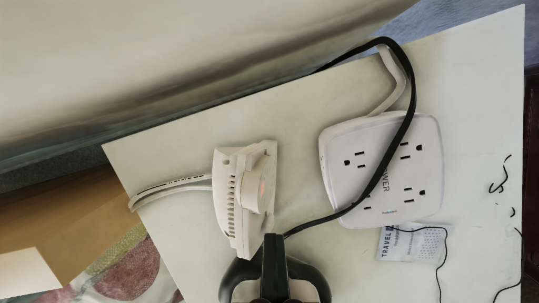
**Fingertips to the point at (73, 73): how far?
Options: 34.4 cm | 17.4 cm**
17.4 cm

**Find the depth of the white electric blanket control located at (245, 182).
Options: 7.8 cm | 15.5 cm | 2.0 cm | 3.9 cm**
15.5 cm

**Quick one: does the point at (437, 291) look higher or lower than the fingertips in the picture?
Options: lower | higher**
lower

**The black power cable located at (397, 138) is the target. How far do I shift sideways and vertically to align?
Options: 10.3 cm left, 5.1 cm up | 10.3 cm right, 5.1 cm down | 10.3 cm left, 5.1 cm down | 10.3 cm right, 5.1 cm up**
10.3 cm right, 5.1 cm up

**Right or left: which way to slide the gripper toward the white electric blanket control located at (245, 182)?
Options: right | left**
left

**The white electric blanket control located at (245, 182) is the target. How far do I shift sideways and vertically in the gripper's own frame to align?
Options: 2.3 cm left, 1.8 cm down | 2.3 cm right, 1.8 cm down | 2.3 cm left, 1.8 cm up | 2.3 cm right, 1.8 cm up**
2.3 cm left, 1.8 cm up

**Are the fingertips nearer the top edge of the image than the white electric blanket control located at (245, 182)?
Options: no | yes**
no

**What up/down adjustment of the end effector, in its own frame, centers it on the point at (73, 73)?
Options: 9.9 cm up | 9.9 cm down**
9.9 cm up

